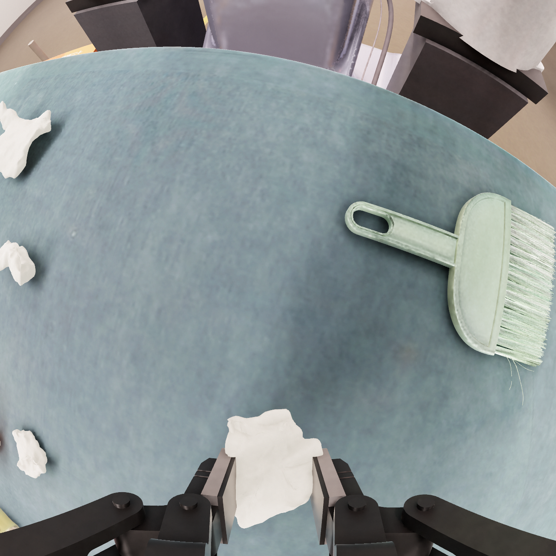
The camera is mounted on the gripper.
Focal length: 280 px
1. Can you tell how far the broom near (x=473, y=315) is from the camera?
15.3cm
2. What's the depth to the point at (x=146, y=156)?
17.5cm
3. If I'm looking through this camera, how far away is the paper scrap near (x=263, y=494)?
8.7cm
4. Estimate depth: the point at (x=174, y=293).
16.4cm
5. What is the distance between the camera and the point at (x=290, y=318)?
16.2cm
